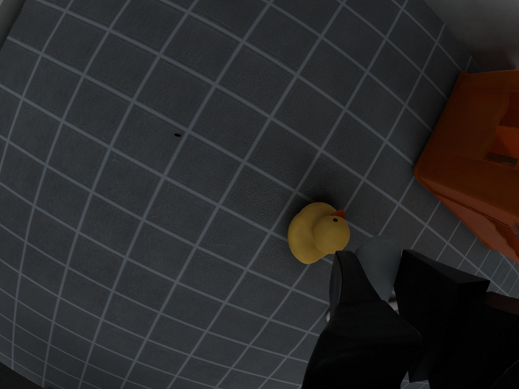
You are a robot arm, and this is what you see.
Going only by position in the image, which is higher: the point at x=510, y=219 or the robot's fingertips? the point at x=510, y=219
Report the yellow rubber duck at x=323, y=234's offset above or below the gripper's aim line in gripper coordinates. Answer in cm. 2.2 cm down
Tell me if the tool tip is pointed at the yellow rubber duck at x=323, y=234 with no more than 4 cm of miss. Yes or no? yes
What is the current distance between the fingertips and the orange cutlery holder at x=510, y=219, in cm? 12.4 cm
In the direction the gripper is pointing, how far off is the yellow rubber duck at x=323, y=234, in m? 0.078 m
